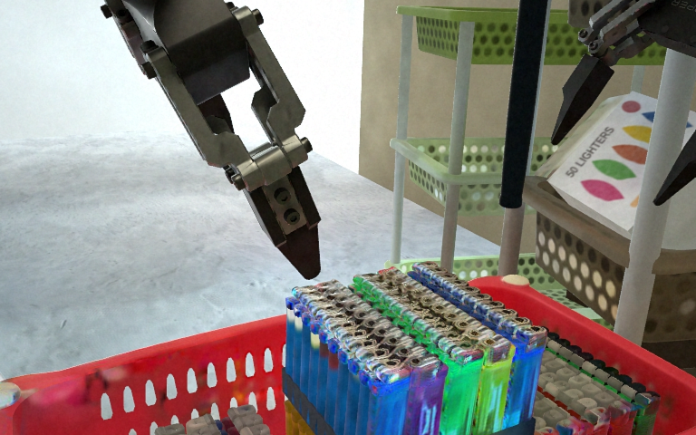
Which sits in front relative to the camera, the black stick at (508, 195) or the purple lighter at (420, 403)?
the purple lighter
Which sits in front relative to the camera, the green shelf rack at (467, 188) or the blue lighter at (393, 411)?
the blue lighter
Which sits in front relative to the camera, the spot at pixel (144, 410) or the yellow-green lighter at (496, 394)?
the yellow-green lighter at (496, 394)
